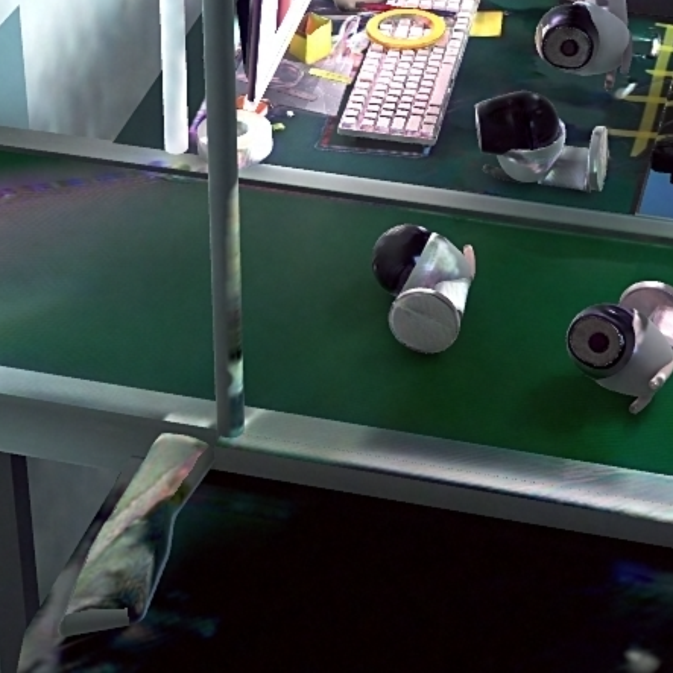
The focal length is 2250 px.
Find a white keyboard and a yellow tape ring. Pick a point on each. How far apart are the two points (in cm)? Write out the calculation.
White keyboard: pixel (386, 90), depth: about 288.6 cm
Yellow tape ring: pixel (429, 18), depth: about 303.7 cm
Gap across the image: about 11.4 cm
Depth gap = 303.7 - 288.6 = 15.1 cm
Straight-line distance = sqrt(gap across the image^2 + depth gap^2) = sqrt(11.4^2 + 15.1^2) = 18.9 cm
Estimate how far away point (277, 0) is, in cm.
279.0
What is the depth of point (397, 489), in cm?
226.7
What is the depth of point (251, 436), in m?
2.316
